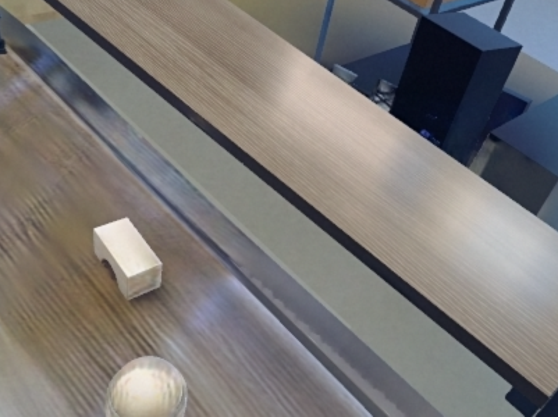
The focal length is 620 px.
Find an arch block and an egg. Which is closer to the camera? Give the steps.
Arch block: pixel (131, 256), depth ≈ 49.0 cm
Egg: pixel (130, 395), depth ≈ 35.8 cm
Depths: 35.8 < 49.0
Closer to the camera: egg
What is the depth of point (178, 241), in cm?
55.3
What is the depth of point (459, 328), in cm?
37.8
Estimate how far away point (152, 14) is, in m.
0.58
